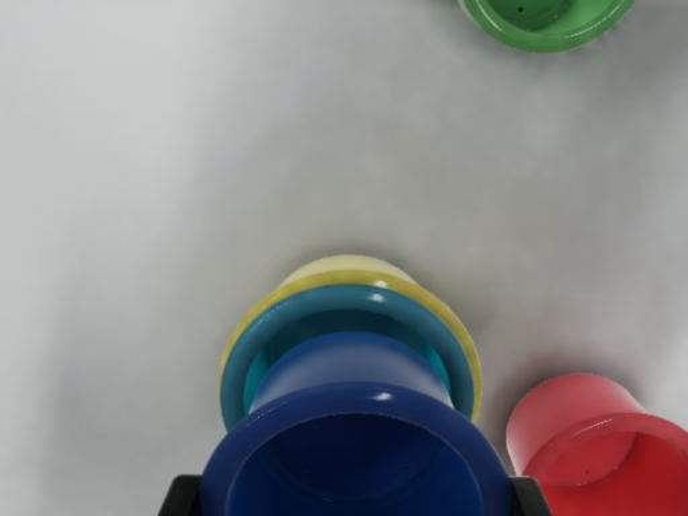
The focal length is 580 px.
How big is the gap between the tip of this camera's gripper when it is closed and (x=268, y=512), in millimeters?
32

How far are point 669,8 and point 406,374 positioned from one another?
15.5cm

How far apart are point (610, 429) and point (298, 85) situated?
6.26 inches

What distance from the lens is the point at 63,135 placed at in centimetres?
20.9

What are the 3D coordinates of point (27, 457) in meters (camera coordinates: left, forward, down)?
(0.137, 0.252, 0.087)

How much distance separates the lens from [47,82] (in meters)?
0.203

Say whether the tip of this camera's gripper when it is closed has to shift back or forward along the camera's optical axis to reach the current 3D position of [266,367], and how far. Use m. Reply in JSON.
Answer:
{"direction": "forward", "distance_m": 0.077}

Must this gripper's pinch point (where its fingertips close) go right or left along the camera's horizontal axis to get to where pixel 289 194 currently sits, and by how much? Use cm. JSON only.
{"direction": "left", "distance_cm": 2.3}

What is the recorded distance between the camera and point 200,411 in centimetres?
24.5

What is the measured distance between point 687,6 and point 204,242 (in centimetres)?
18.8

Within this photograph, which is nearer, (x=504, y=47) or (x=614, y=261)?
(x=504, y=47)

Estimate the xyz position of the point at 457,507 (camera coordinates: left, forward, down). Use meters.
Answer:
(-0.030, 0.155, 0.066)

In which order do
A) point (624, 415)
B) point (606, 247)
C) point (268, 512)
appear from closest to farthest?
point (268, 512) → point (624, 415) → point (606, 247)

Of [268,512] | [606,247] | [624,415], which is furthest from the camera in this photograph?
[606,247]

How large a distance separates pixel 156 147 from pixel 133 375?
0.095 metres

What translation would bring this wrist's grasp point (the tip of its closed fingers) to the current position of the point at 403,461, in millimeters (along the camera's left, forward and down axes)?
(-16, 29, 5)

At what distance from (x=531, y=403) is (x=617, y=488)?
0.055 m

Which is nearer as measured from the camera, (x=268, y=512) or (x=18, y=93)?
(x=268, y=512)

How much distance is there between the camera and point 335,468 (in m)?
0.177

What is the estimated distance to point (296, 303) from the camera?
0.174 m

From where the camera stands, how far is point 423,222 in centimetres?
21.9

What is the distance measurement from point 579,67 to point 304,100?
96 mm

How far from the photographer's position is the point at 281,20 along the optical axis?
197 millimetres

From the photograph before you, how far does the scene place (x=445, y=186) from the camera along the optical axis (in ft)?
0.705

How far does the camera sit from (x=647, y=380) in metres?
0.241

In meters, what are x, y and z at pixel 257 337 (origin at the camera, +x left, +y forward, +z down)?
(0.026, 0.177, 0.024)
